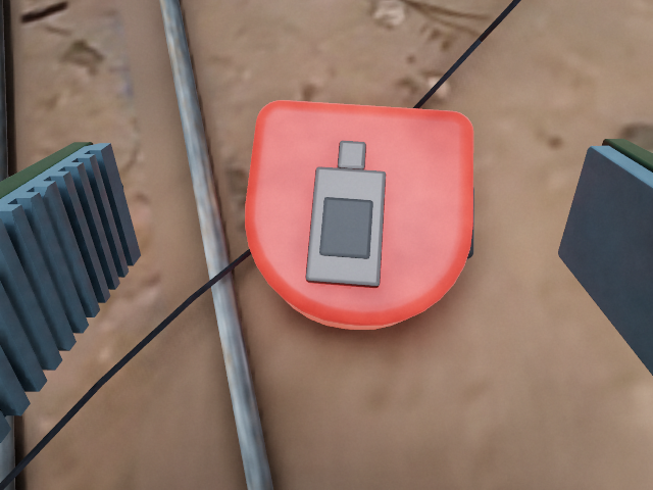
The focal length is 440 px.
the loose rebar bar at <185, 90> range from camera:
170 mm
depth at the red tape measure at <359, 227>:
120 mm
estimated 3D distance, the thin dark grey wire at <86, 398> to the loose rebar bar at <185, 90>:
113 mm
d(the point at <608, 442>, the red tape measure at <359, 227>):
105 mm
viewer distance to the thin dark grey wire at <86, 398>:
128 mm
distant one of the point at <371, 241>, the point at <389, 347>:
The point at <389, 347>
range to the point at <289, 245>:
123 mm
